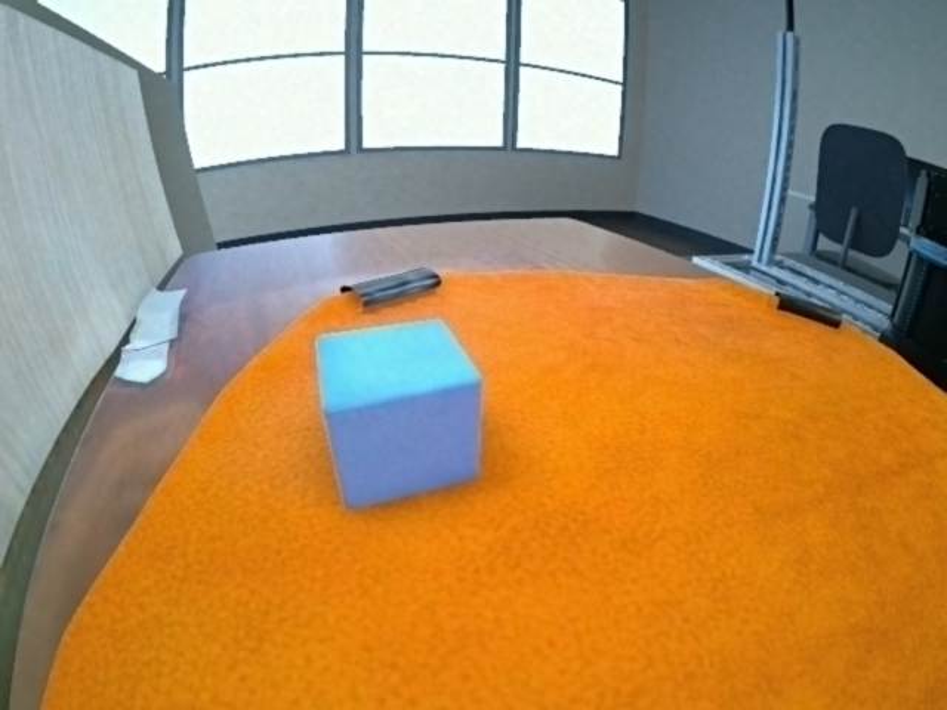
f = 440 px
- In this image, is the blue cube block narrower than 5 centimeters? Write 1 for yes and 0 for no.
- 1
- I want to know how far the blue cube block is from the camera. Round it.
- ~8 centimeters
